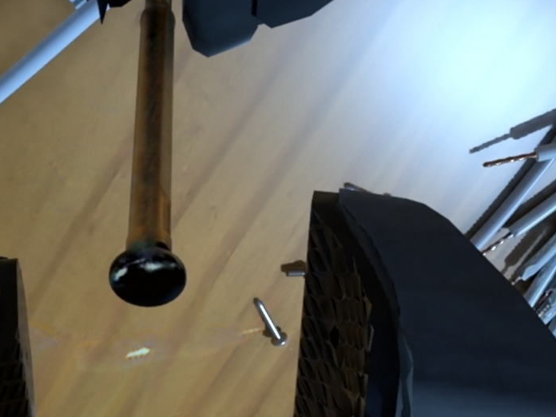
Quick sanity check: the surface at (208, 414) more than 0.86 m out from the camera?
no
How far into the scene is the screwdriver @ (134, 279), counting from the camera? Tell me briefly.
Looks like 0.131 m.
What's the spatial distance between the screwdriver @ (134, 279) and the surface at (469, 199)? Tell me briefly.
0.218 m or so.
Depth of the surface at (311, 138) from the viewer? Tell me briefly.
About 0.304 m.
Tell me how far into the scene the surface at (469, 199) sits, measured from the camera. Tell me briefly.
Somewhere near 0.335 m.
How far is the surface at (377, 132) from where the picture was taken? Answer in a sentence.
The depth is 0.310 m.
